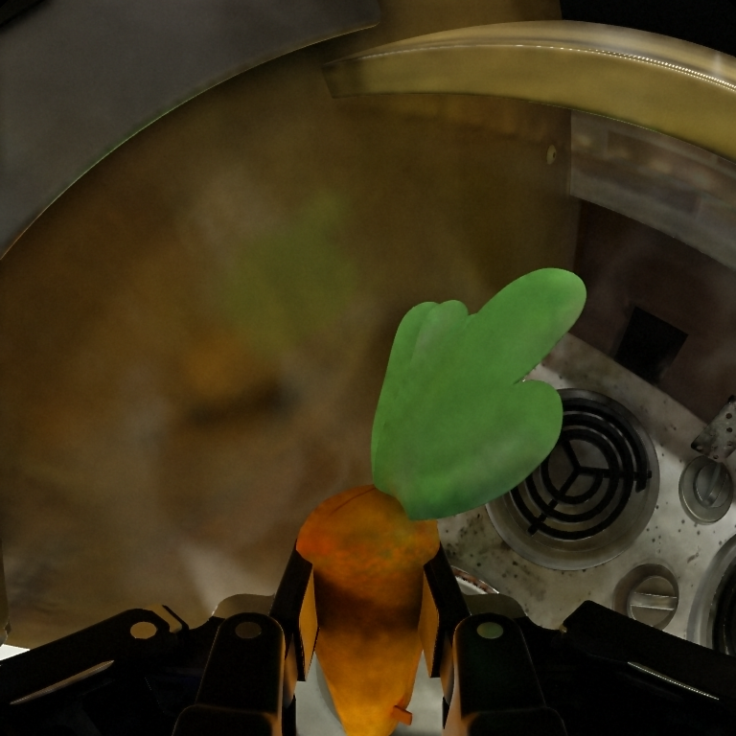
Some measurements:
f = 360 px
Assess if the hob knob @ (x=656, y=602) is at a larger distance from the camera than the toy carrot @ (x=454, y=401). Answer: Yes.
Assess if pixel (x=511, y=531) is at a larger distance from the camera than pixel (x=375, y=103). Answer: Yes.
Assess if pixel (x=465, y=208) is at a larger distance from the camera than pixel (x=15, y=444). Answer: Yes.
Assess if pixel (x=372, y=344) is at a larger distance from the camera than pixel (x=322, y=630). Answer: Yes.
